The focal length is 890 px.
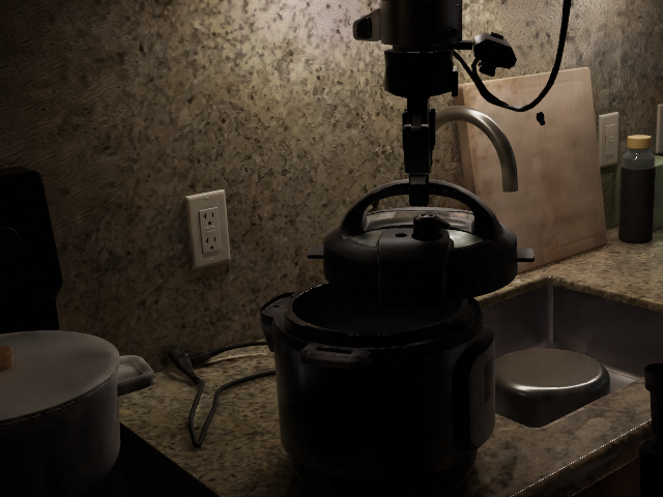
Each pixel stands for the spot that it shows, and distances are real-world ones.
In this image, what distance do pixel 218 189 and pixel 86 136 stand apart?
0.746ft

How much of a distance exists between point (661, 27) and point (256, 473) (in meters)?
1.50

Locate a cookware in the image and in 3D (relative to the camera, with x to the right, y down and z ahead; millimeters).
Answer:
[49, 378], at (-279, 129, 885)

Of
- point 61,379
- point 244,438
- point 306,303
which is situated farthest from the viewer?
point 244,438

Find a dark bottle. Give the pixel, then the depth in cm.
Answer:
[643,181], 186.6 cm

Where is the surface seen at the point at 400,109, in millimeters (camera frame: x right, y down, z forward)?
(122, -246, 1578)

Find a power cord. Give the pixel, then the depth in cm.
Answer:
(180, 357), 134.2 cm

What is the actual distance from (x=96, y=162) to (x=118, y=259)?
14.5 centimetres

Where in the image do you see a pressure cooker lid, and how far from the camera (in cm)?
[395, 241], 95.2 cm

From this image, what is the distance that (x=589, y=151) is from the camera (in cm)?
185.5

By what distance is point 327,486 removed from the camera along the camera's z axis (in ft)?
3.19

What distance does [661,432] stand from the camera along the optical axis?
0.61 meters

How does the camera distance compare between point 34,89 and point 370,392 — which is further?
point 34,89

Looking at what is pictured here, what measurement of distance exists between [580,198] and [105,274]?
101.7cm

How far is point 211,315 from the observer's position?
1.41 meters

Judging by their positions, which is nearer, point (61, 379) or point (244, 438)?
point (61, 379)

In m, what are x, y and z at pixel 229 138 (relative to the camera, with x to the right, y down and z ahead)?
(-0.157, -0.169, 1.371)

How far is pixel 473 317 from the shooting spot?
995 millimetres

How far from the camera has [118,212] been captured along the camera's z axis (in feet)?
4.19

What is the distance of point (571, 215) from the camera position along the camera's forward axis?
182.4 cm

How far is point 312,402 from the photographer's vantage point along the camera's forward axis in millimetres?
942
